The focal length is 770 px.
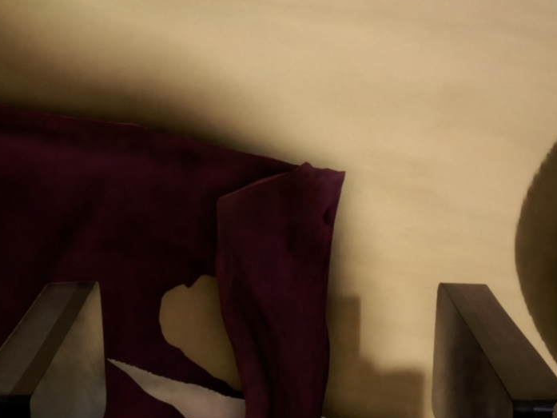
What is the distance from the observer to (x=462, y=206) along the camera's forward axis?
161 millimetres

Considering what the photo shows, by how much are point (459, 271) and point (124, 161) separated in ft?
0.242

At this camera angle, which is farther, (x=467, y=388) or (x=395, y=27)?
(x=395, y=27)

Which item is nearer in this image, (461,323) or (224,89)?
(461,323)

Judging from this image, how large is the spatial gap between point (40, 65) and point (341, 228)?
6.9 centimetres

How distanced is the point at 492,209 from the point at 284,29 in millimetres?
57

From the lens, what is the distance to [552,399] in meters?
0.081

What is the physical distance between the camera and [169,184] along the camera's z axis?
15.0 centimetres

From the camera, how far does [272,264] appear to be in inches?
5.71

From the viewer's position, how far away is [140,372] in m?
0.165

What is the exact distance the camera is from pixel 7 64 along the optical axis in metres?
0.152

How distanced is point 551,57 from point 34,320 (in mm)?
111

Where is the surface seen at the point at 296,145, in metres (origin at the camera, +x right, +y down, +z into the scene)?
(0.004, -0.013, 0.157)

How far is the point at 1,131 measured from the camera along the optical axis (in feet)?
0.491

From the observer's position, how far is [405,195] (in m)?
0.160

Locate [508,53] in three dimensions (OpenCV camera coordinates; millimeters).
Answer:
(45, -31, 153)

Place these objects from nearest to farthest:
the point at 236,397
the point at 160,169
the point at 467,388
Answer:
the point at 467,388
the point at 160,169
the point at 236,397

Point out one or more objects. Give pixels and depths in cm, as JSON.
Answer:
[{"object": "white cloth", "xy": [212, 412], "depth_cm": 16.6}]
